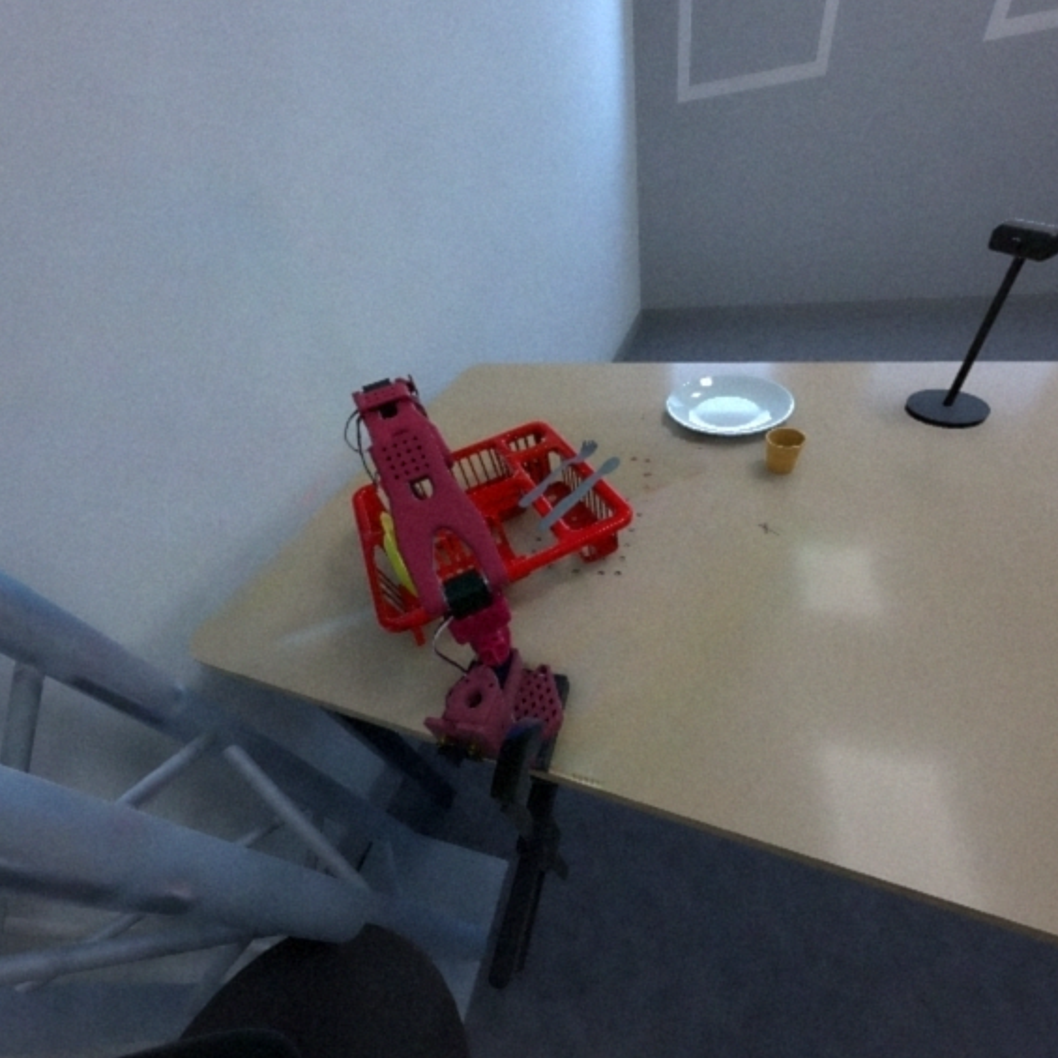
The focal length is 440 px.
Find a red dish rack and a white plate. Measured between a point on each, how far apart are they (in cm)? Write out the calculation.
Red dish rack: at (588, 530), depth ≈ 48.6 cm
White plate: at (725, 397), depth ≈ 76.9 cm
Difference in the image plane ≈ 34.4 cm
Depth difference = 76.9 - 48.6 = 28.3 cm
Distance = √(difference in the image plane² + depth difference²) = √(34.4² + 28.3²) = 44.5 cm
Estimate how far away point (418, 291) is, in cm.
96.4
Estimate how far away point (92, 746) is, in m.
0.53
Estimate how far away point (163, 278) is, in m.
0.54
